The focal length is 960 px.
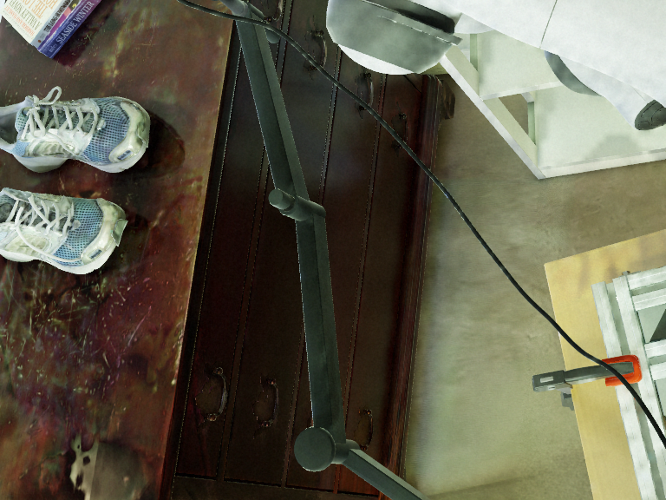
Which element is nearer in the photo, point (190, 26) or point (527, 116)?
point (190, 26)

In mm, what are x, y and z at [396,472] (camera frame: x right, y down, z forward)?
(119, 414, 1786)

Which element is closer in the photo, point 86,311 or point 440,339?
point 86,311

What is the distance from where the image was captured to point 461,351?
1.900 meters

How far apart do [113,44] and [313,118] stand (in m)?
0.334

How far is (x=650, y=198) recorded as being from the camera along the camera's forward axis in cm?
179.9

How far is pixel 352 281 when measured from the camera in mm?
1681

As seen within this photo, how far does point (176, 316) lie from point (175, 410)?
123mm

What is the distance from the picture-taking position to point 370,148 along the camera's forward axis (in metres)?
1.745

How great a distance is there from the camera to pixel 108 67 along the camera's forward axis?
1444mm

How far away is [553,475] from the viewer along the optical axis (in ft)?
5.756

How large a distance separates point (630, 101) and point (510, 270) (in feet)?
2.797

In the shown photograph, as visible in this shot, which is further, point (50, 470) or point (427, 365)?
point (427, 365)

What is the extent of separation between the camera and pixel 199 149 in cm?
131.8

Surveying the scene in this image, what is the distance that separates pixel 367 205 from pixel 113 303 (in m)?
0.571

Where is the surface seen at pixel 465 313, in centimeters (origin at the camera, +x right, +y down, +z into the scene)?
(26.4, 12.7, 191.7)

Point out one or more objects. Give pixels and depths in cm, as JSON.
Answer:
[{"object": "dark brown furniture", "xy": [387, 221], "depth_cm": 180.5}, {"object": "blue grey sneaker", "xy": [48, 141], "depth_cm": 133.9}, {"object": "paperback", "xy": [65, 30], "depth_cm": 148.7}]

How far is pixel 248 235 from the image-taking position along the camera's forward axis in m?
1.396
